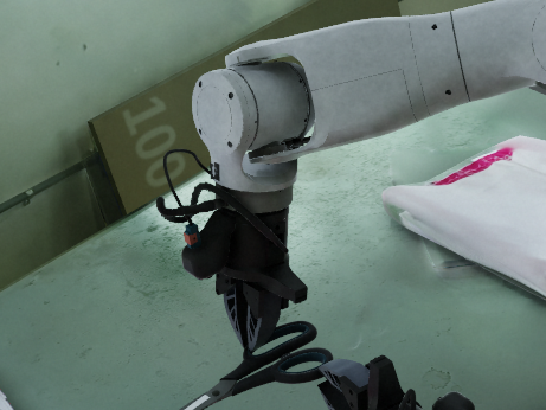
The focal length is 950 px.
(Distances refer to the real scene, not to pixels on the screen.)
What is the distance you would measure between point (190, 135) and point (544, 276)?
5.083 feet

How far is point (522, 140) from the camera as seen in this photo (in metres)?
1.607

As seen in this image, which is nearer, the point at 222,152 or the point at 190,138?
the point at 222,152

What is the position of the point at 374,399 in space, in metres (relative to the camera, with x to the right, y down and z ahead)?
(0.090, 0.172, 0.830)

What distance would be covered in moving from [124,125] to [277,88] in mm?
1685

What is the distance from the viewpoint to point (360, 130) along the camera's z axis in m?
0.838

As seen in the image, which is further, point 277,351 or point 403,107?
point 277,351

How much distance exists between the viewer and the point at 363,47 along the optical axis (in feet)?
2.702

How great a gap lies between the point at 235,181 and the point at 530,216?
0.653 meters

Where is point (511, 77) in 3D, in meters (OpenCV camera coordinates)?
(0.203, -0.109, 0.805)

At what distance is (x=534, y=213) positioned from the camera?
4.555ft

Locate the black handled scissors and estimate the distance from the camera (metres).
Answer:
(225, 389), 0.935 metres

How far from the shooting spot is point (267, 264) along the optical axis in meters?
0.916

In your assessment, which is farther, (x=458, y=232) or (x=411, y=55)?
(x=458, y=232)

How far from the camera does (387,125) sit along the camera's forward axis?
0.834 m

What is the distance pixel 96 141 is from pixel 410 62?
1.730 meters

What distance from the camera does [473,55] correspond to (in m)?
0.802

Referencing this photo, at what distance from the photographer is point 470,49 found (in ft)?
2.632
